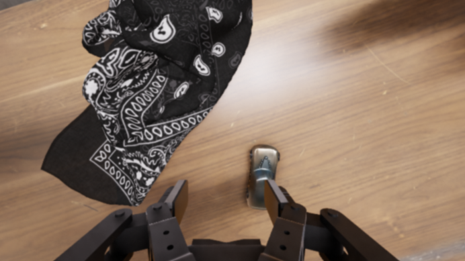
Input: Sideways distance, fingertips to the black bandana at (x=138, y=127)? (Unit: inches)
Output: 3.4 inches left
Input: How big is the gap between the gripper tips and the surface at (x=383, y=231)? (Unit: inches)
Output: about 9.4 inches
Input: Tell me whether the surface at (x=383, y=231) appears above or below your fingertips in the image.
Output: below
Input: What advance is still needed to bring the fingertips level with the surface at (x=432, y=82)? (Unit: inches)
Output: about 3.2 inches
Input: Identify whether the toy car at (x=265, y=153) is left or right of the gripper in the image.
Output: right
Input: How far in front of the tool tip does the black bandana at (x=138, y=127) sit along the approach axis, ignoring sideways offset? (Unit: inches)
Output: about 1.2 inches
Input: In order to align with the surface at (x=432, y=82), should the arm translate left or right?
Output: right
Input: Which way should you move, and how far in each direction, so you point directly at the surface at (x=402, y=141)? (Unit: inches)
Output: 8.9 inches right, 1.0 inches up
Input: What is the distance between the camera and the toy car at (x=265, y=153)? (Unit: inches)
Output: about 8.5 inches
